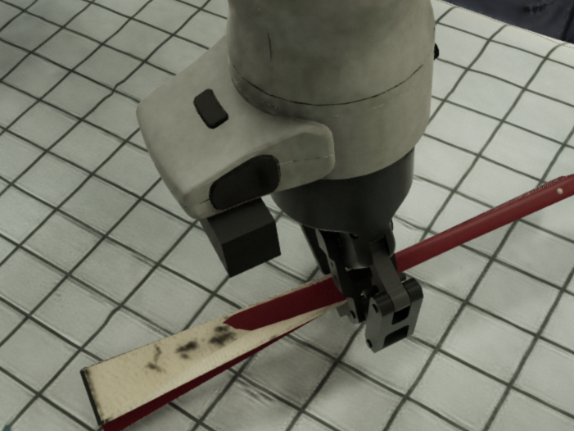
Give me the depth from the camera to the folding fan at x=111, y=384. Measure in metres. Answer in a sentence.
The z-distance from the camera to the folding fan at x=111, y=384 is 0.455 m.
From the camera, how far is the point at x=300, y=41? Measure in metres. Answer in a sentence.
The camera sees the point at x=300, y=41 at a depth of 0.303 m.
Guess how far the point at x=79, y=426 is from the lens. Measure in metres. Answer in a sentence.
The estimated depth of the point at x=79, y=426 from the camera is 0.491 m.
